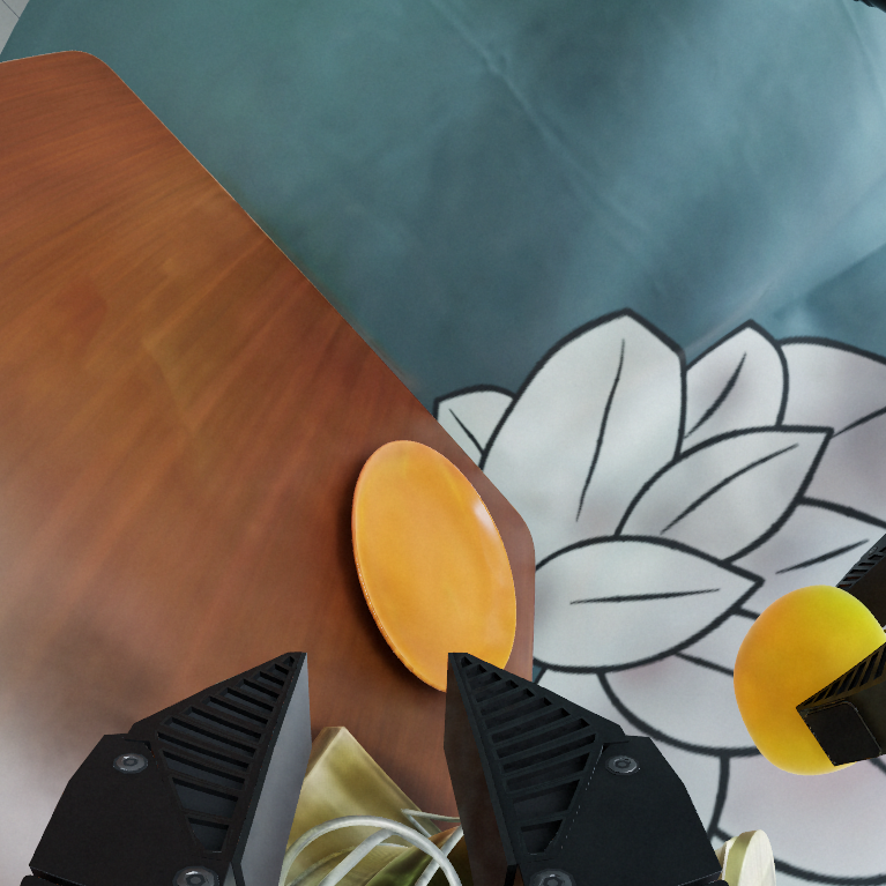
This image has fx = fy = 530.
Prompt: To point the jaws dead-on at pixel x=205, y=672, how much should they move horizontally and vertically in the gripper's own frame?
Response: left 3.3 inches, then down 2.3 inches

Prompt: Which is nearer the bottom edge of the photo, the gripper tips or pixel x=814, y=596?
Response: the gripper tips

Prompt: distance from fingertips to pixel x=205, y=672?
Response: about 6.2 inches

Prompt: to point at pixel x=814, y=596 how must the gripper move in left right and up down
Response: right 5.9 inches, then up 0.1 inches

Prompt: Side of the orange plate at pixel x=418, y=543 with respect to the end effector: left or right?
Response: right

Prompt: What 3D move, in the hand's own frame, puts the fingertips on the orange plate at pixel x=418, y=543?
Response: right 1.2 inches, then down 1.2 inches, then forward 11.5 inches

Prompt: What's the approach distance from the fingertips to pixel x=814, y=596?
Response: about 0.9 inches

